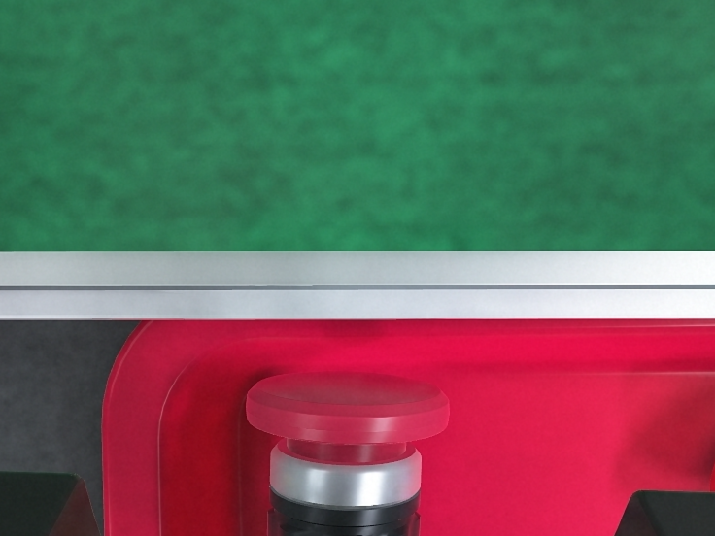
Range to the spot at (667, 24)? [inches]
5.2 inches

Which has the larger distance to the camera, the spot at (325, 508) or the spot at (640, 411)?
the spot at (640, 411)

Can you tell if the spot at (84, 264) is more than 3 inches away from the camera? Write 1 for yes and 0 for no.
1

